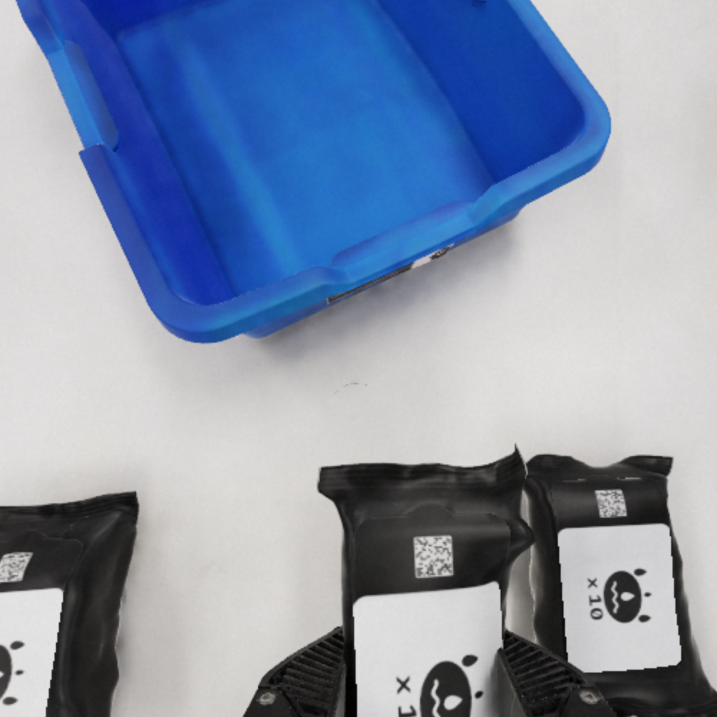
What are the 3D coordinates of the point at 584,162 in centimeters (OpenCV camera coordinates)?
(10.8, -9.0, 20.5)

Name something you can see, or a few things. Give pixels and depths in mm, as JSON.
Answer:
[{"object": "blue bin", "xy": [320, 115], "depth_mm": 326}]

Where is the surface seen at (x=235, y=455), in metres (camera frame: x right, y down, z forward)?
(-0.070, 0.059, 0.253)

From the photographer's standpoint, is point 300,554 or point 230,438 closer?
point 300,554

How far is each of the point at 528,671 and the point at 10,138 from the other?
442 mm

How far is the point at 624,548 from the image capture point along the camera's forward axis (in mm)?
179

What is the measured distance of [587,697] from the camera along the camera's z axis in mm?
104

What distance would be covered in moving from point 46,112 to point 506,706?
0.445 metres

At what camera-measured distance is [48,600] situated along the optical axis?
196 millimetres

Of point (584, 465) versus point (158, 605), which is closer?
point (584, 465)

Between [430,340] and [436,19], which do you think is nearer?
[430,340]

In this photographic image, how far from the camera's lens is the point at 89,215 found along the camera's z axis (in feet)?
1.041

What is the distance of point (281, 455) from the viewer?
0.250 meters

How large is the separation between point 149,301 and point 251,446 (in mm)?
98

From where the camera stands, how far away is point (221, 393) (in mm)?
266

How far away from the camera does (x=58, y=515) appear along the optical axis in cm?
22.5

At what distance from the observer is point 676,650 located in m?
0.169

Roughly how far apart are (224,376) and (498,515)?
18.7cm
